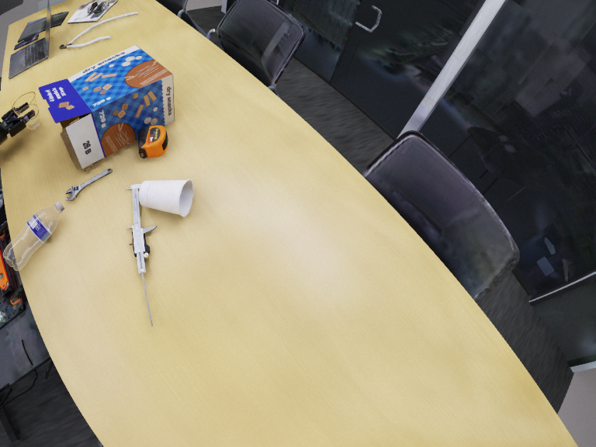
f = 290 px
What depth would a depth sensor at the camera report for the white paper cup at (156, 196)? 57.6 centimeters
Tell me whether the cardboard box at (123, 94) is closer to the camera than the laptop at (32, 52). Return a boolean. True
Along the viewing direction, how far away is the silver wrench at (73, 195)? 57.6 centimeters
Please tell me the depth of the orange tape measure at (147, 137) as seen from the camera. 65.7 centimeters
